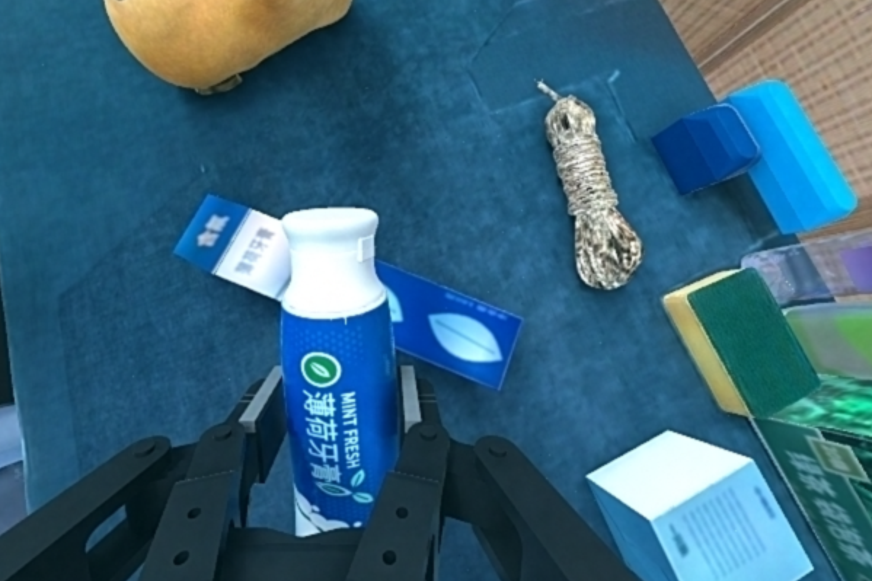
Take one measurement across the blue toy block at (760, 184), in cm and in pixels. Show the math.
Actual size ≈ 12.7 cm
Edges: (713, 106), (791, 234)
Size in pixels = √((791 − 713)² + (234 − 106)²) = 150 px
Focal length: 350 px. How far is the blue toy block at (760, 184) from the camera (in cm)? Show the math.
Distance from the camera = focal length × actual size ÷ size in pixels = 350 × 12.7 ÷ 150 = 29.6 cm
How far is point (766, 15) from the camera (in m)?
0.808
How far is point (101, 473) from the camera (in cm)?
8.6
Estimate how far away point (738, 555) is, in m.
0.217
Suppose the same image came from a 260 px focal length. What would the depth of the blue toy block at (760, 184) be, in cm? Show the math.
Distance from the camera = focal length × actual size ÷ size in pixels = 260 × 12.7 ÷ 150 = 22.0 cm
